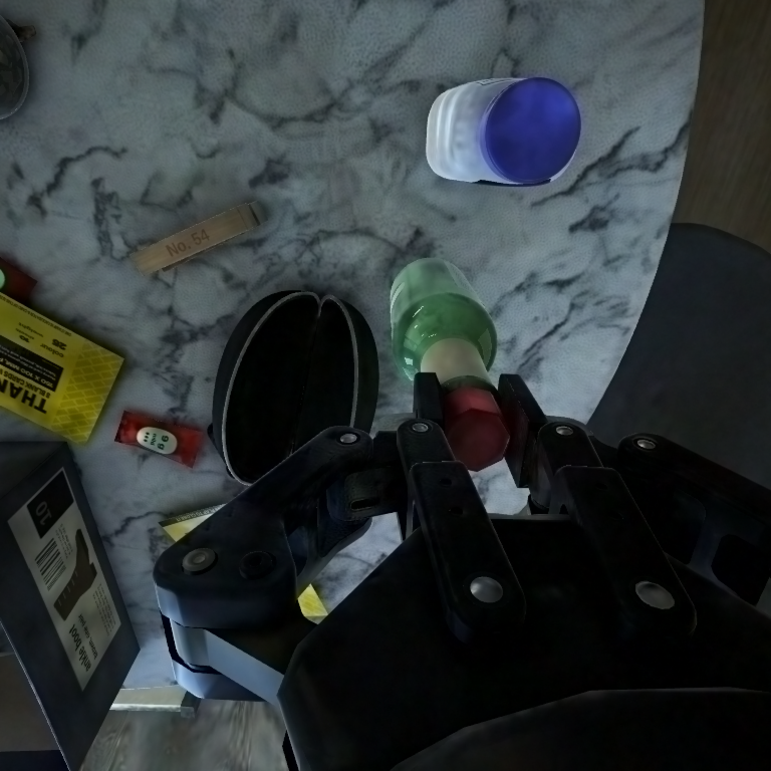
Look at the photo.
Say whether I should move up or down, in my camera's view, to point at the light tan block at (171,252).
Go up to aim at the light tan block at (171,252).

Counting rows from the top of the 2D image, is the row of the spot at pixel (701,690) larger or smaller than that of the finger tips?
The row number is larger for the spot at pixel (701,690).

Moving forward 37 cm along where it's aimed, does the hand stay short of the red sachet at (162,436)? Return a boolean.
false

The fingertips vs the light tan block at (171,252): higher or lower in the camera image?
The fingertips are lower in the camera image.

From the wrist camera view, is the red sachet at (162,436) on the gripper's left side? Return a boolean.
true

